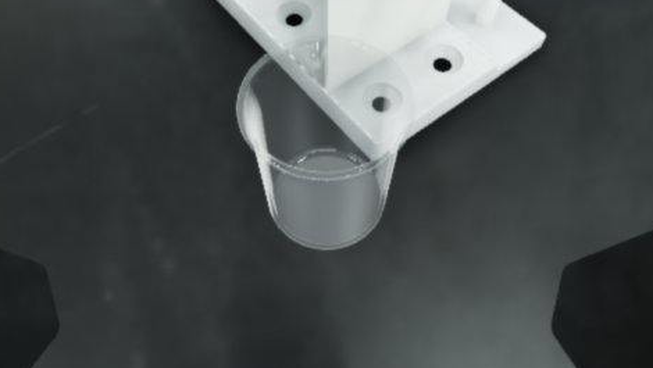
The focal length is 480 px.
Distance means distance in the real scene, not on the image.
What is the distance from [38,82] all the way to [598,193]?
9.27 inches

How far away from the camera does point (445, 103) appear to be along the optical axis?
192 millimetres

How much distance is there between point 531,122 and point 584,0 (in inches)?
3.16

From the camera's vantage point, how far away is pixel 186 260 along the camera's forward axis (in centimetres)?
17.1

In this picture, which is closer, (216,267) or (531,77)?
(216,267)

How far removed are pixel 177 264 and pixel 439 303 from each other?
9.3 centimetres

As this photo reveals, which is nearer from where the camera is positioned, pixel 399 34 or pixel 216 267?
pixel 216 267

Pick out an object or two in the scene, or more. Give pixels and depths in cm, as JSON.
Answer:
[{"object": "clear glass beaker", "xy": [331, 179], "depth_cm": 11.8}]

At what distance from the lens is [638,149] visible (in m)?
0.19

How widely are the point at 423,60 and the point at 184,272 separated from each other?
0.415 ft

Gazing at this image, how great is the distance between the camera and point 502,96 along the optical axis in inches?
8.06

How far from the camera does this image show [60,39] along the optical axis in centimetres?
22.1

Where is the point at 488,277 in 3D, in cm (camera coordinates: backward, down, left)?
(-16.8, 3.2, -5.6)

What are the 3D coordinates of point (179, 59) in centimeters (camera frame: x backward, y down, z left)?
(-21.5, -5.6, 6.6)

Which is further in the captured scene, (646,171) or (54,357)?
(646,171)

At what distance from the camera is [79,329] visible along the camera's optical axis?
15.9cm

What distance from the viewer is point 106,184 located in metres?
0.18

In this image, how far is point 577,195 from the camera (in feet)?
0.60
